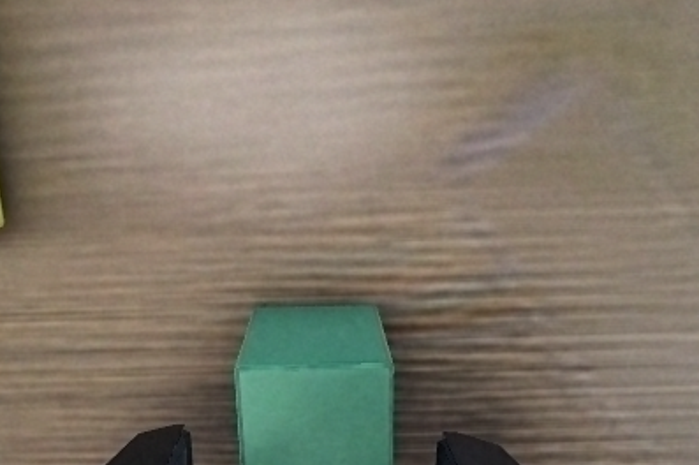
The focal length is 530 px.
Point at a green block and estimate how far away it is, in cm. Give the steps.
Pixel: (310, 393)
Endpoints: (239, 439), (392, 439)
Size in pixels = 392 - 239 = 153 px
Physical size ~ 2.8 cm
Depth = focal length * physical size / size in pixels = 530 * 2.8 / 153 = 9.7 cm
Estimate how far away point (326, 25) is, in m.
0.11
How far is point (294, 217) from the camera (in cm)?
11.7
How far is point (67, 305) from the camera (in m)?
0.12
